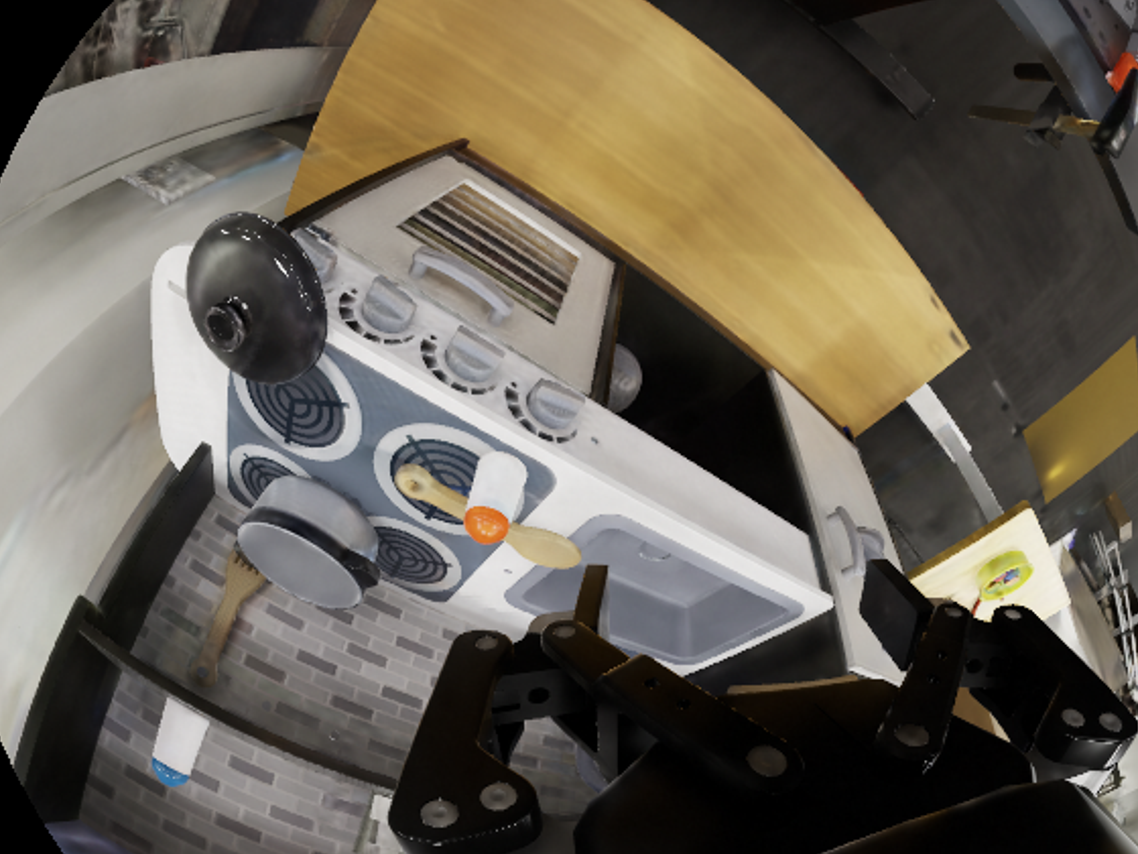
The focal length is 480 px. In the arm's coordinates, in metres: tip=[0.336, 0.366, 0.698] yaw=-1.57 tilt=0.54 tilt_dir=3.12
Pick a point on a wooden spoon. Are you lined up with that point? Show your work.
Wooden spoon: pixel (555, 552)
Spot straight below the gripper: (672, 183)
Gap right in the image: about -0.101 m
Gap up in the image: about -0.164 m
Image right, in the arm's axes = (cos(yaw), sin(yaw)) = (cos(-1.57), sin(-1.57)) = (0.001, -1.000)
Image up, in the arm's axes = (-sin(yaw), cos(yaw)) = (1.000, 0.001)
Move = gap right * image right + gap up * image up = -0.101 * (0.001, -1.000) + (-0.164) * (1.000, 0.001) = (-0.164, 0.101) m
Goal = tip + move = (0.336, 0.366) + (-0.164, 0.101) = (0.172, 0.467) m
Distance to move = sqrt((-0.164)^2 + 0.101^2) = 0.193 m
Lined up (within 0.02 m)? 0.193 >= 0.02, so no
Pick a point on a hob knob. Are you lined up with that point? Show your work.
Hob knob: pixel (547, 409)
Spot straight below the gripper: (672, 183)
Gap right in the image: about -0.102 m
Gap up in the image: about -0.065 m
Image right, in the arm's axes = (cos(yaw), sin(yaw)) = (cos(-1.57), sin(-1.57)) = (0.001, -1.000)
Image up, in the arm's axes = (-sin(yaw), cos(yaw)) = (1.000, 0.001)
Move = gap right * image right + gap up * image up = -0.102 * (0.001, -1.000) + (-0.065) * (1.000, 0.001) = (-0.065, 0.102) m
Goal = tip + move = (0.336, 0.366) + (-0.065, 0.102) = (0.271, 0.468) m
Distance to move = sqrt((-0.065)^2 + 0.102^2) = 0.121 m
Lined up (within 0.02 m)? 0.121 >= 0.02, so no
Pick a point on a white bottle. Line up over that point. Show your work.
White bottle: pixel (502, 501)
Spot straight below the gripper: (672, 183)
Gap right in the image: about -0.118 m
Gap up in the image: about -0.073 m
Image right, in the arm's axes = (cos(yaw), sin(yaw)) = (cos(-1.57), sin(-1.57)) = (0.001, -1.000)
Image up, in the arm's axes = (-sin(yaw), cos(yaw)) = (1.000, 0.001)
Move = gap right * image right + gap up * image up = -0.118 * (0.001, -1.000) + (-0.073) * (1.000, 0.001) = (-0.073, 0.118) m
Goal = tip + move = (0.336, 0.366) + (-0.073, 0.118) = (0.263, 0.484) m
Distance to move = sqrt((-0.073)^2 + 0.118^2) = 0.139 m
Already lined up (within 0.02 m)? 0.139 >= 0.02, so no
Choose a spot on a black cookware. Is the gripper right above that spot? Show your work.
Black cookware: pixel (275, 295)
Spot straight below the gripper: (672, 183)
Gap right in the image: about -0.237 m
Gap up in the image: about 0.067 m, ignoring height (the point only appears below the landing spot because of the viewpoint)
Image right, in the arm's axes = (cos(yaw), sin(yaw)) = (cos(-1.57), sin(-1.57)) = (0.001, -1.000)
Image up, in the arm's axes = (-sin(yaw), cos(yaw)) = (1.000, 0.001)
Move = gap right * image right + gap up * image up = -0.237 * (0.001, -1.000) + 0.067 * (1.000, 0.001) = (0.067, 0.237) m
Goal = tip + move = (0.336, 0.366) + (0.067, 0.237) = (0.403, 0.603) m
Distance to move = sqrt(0.067^2 + 0.237^2) = 0.246 m
Lined up (within 0.02 m)? 0.246 >= 0.02, so no
